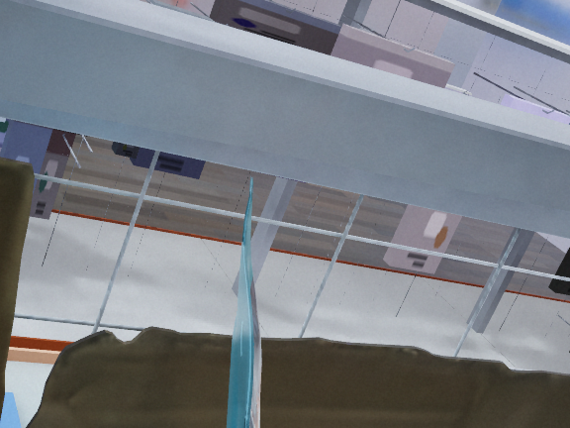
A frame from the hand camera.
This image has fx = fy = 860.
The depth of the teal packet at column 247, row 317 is 164 millimetres.
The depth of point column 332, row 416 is 452 millimetres.
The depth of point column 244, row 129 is 349 millimetres.
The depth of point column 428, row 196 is 440 millimetres.
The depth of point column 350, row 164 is 379 millimetres.
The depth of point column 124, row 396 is 391 millimetres.
